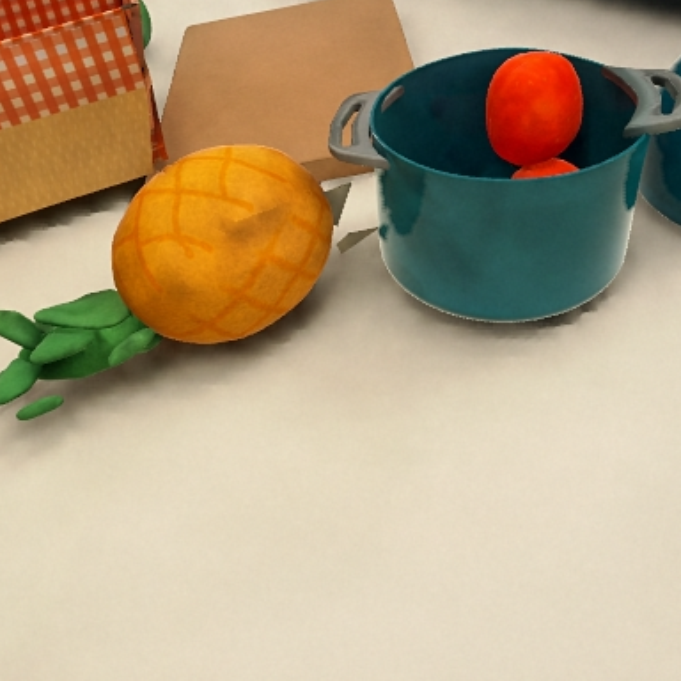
the round red-orange toy fruit at (540, 123) width, estimated (m): 0.042
est. distance the round red-orange toy fruit at (540, 123) to the teal pot at (431, 172) (m): 0.067
